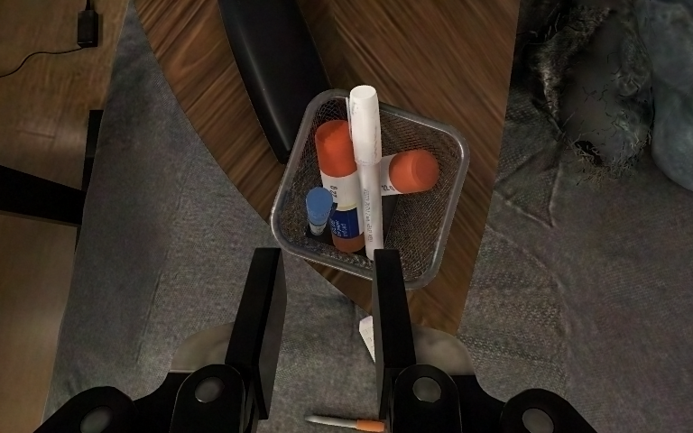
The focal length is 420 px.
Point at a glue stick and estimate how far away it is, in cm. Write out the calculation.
Location: (412, 176)
Endpoints: (406, 151), (412, 193)
Span in pixels = √((412 - 406)² + (193 - 151)²) = 42 px
Real span ≈ 2.6 cm
Depth = focal length · real span / span in pixels = 420 · 2.6 / 42 = 26.0 cm
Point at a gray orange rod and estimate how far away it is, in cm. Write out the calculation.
Location: (356, 424)
Endpoints: (305, 419), (384, 427)
Span in pixels = √((384 - 305)² + (427 - 419)²) = 79 px
Real span ≈ 14.2 cm
Depth = focal length · real span / span in pixels = 420 · 14.2 / 79 = 75.5 cm
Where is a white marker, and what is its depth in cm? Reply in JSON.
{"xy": [365, 96], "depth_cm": 22.6}
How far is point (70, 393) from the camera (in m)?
0.79
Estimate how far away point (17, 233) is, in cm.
123.7
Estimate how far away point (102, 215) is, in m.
0.83
